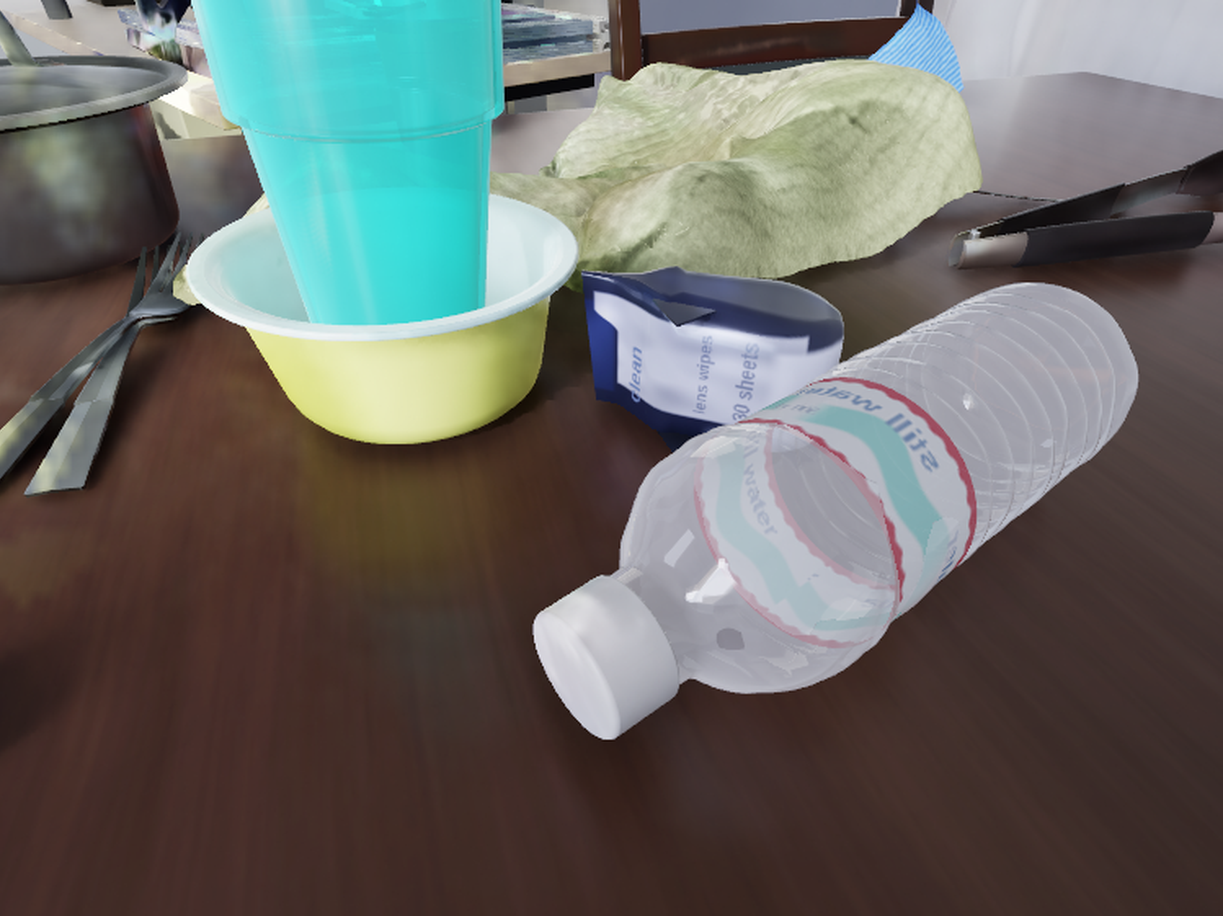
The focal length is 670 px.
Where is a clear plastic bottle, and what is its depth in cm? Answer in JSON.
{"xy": [800, 554], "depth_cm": 13.2}
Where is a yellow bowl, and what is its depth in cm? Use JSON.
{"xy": [441, 366], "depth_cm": 22.0}
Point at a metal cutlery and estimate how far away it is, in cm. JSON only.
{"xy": [54, 391], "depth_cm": 26.6}
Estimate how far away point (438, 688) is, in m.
0.172
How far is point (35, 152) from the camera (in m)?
0.324
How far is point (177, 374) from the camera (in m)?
0.292
